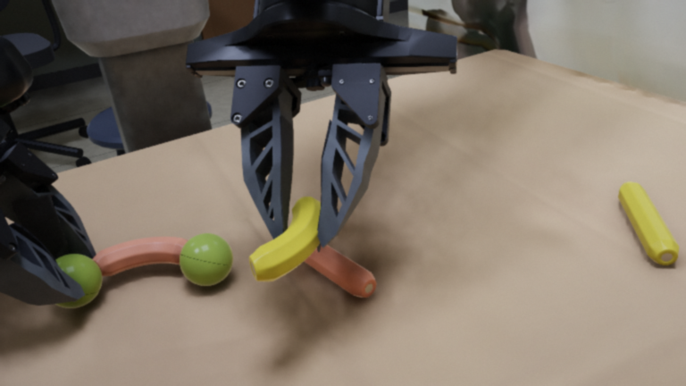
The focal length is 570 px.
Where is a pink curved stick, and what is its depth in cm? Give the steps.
Location: (160, 248)
Endpoints: (138, 239), (142, 265)
Apparent size = √((142 - 138)² + (265 - 239)²) = 26 px
Actual size ≈ 1.8 cm
Depth = focal length × actual size / apparent size = 570 × 1.8 / 26 = 39.5 cm
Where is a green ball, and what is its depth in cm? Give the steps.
Location: (201, 262)
Endpoints: (179, 259), (233, 259)
Apparent size = 233 - 179 = 54 px
Actual size ≈ 3.3 cm
Depth = focal length × actual size / apparent size = 570 × 3.3 / 54 = 34.8 cm
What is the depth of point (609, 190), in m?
0.44
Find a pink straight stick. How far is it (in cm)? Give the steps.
Location: (344, 266)
Endpoints: (334, 282), (350, 259)
Apparent size = √((350 - 334)² + (282 - 259)²) = 28 px
Actual size ≈ 1.8 cm
Depth = focal length × actual size / apparent size = 570 × 1.8 / 28 = 36.6 cm
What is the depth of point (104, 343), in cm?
33.5
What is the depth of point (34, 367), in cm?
32.3
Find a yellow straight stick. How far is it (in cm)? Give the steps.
Location: (633, 202)
Endpoints: (635, 231), (660, 215)
Apparent size = √((660 - 635)² + (231 - 215)²) = 30 px
Actual size ≈ 1.9 cm
Depth = focal length × actual size / apparent size = 570 × 1.9 / 30 = 36.1 cm
